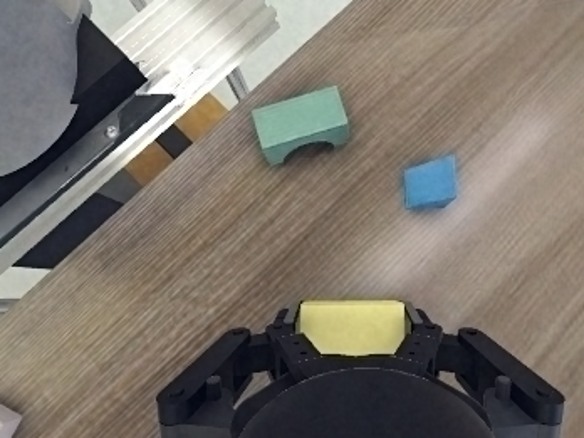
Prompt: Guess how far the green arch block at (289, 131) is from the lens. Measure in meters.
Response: 0.230 m

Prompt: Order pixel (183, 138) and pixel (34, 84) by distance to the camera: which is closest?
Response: Pixel (34, 84)

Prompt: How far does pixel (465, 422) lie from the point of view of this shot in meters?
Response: 0.064 m

